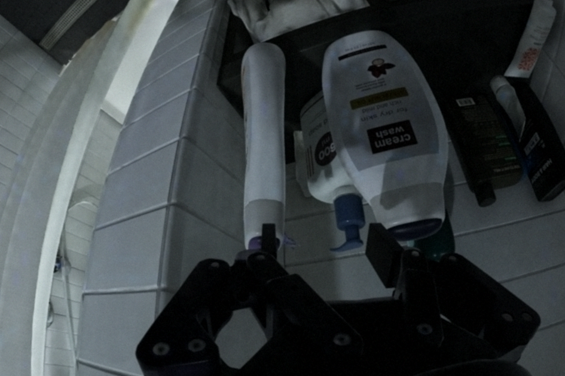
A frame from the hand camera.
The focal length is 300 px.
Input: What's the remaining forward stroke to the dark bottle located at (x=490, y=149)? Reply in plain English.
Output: The forward distance from the fingertips along the tool axis to the dark bottle located at (x=490, y=149) is 142 mm.
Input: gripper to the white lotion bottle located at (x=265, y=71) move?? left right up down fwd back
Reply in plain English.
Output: The arm brings its fingertips to the white lotion bottle located at (x=265, y=71) by translating the gripper 32 mm to the left, 107 mm up and 122 mm forward.
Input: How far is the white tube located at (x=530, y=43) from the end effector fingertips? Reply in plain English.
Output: Straight-line range from the fingertips to the white tube located at (x=530, y=43): 362 mm.
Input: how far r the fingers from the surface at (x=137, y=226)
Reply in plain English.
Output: From the fingertips, the distance to the surface at (x=137, y=226) comes to 175 mm.
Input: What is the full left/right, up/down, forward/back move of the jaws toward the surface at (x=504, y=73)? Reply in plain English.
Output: The three-part move needed to put the fingertips on the surface at (x=504, y=73) is 300 mm to the right, 158 mm up and 177 mm forward.
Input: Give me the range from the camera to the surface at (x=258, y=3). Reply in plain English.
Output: The distance from the camera to the surface at (x=258, y=3) is 403 mm.
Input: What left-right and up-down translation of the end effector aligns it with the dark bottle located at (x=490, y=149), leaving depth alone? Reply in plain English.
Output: For the TCP to aim directly at the dark bottle located at (x=490, y=149), the required in-plane correction is 250 mm to the right and 47 mm up.
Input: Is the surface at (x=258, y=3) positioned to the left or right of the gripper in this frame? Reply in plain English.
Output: The side of the gripper that the surface at (x=258, y=3) is on is the left.
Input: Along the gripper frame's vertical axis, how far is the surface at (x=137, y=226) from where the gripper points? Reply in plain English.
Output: For the arm to point straight at the surface at (x=137, y=226), its up/down shift in the gripper's own frame is 30 mm down.
